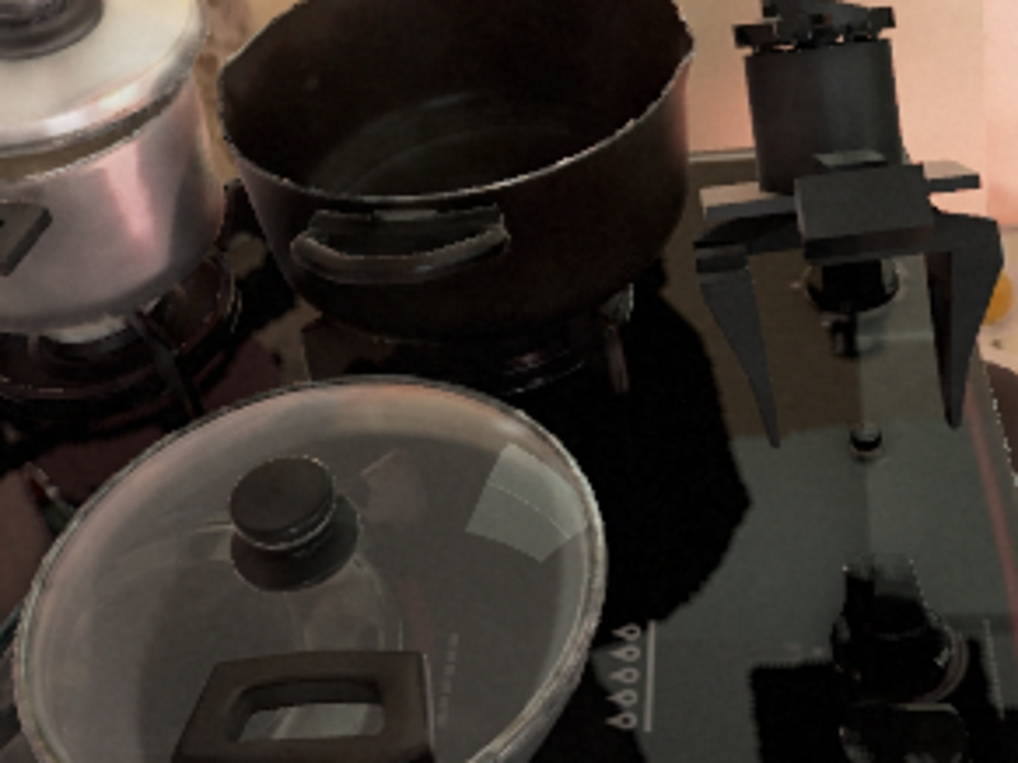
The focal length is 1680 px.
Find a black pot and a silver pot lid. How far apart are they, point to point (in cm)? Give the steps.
Black pot: pixel (369, 190), depth: about 91.6 cm
Silver pot lid: pixel (5, 36), depth: about 84.6 cm
Offset in the image plane: about 19.4 cm
Depth offset = 91.6 - 84.6 = 7.0 cm
Straight-line distance = sqrt(offset in the image plane^2 + depth offset^2) = sqrt(19.4^2 + 7.0^2) = 20.6 cm
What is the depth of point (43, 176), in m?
0.792
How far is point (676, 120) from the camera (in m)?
0.791
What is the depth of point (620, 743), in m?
0.660
